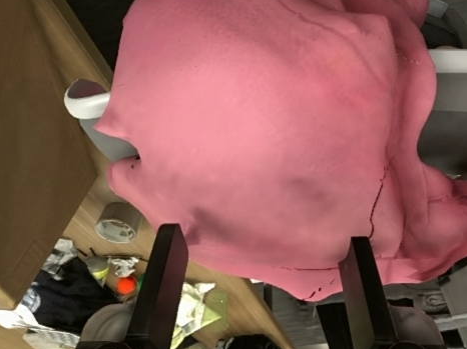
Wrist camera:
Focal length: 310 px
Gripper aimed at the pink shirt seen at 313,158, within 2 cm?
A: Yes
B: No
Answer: B
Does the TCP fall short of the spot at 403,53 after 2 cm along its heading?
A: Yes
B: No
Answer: A
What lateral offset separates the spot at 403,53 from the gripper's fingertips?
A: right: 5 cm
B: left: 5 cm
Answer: A
